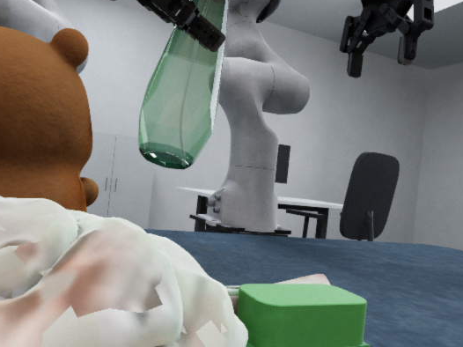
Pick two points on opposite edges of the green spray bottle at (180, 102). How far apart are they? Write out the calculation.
Physical size ≈ 15.1 cm
Edge pixels: (163, 167), (198, 40)
Size in the image = √((198 - 163)² + (167 - 40)²) = 132 px
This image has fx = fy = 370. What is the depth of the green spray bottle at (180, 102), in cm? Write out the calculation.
Depth = focal length · physical size / size in the image = 370 · 15.1 / 132 = 42.3 cm
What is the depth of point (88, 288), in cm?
6.9
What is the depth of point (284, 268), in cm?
49.2
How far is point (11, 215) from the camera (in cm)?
8.3
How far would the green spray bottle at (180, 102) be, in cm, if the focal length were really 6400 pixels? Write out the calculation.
Depth = focal length · physical size / size in the image = 6400 · 15.1 / 132 = 732.1 cm
